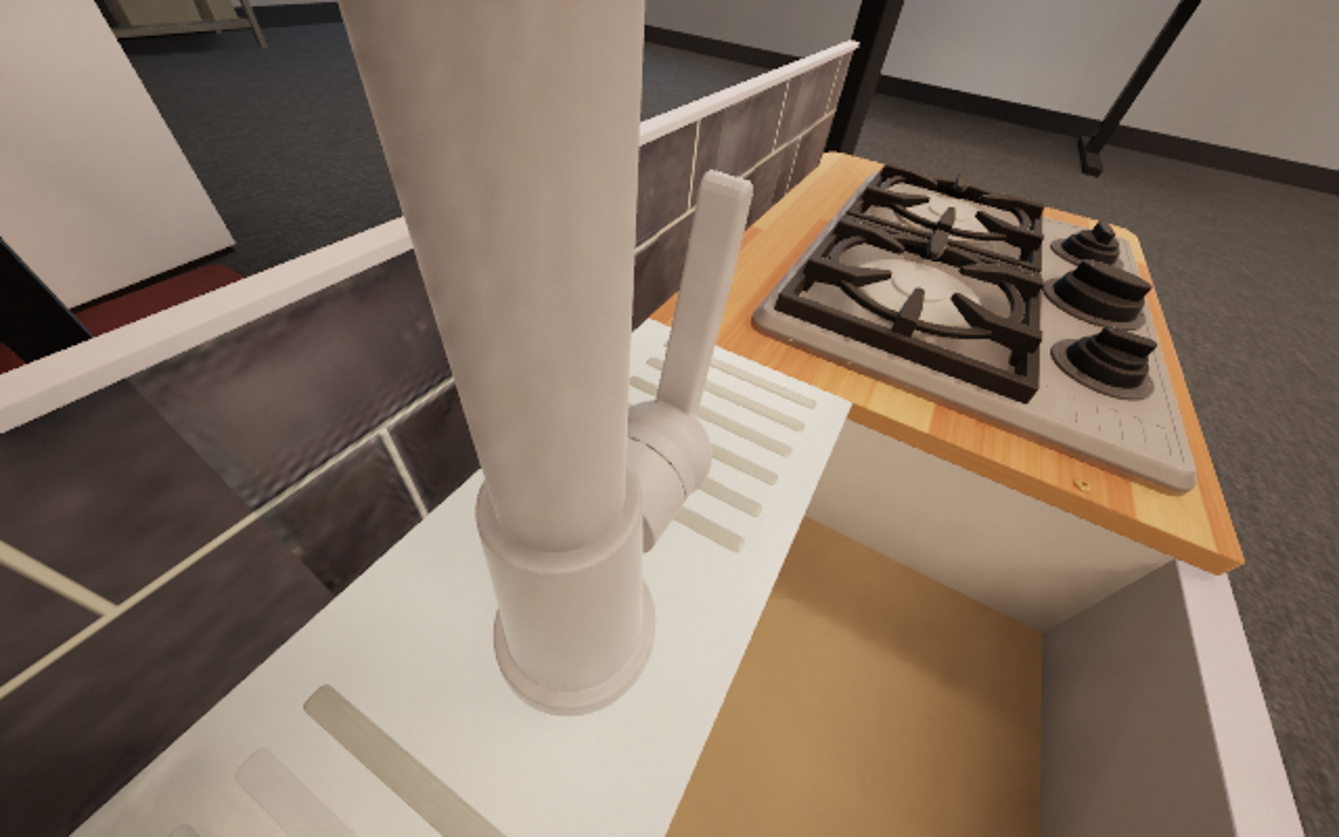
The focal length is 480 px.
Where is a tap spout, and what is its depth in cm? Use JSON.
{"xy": [540, 176], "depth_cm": 4.4}
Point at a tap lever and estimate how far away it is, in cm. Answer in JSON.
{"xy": [727, 195], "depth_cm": 10.8}
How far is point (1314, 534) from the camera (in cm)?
89.4
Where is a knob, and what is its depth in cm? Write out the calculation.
Pixel: (1084, 293)
Opposite edges: (1090, 315), (1110, 266)
Span in the image = √((1110 - 1090)² + (315 - 266)²) = 53 px
True span ≈ 3.3 cm
Depth = focal length × true span / span in the image = 480 × 3.3 / 53 = 29.9 cm
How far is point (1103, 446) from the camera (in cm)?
21.9
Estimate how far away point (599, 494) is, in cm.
8.4
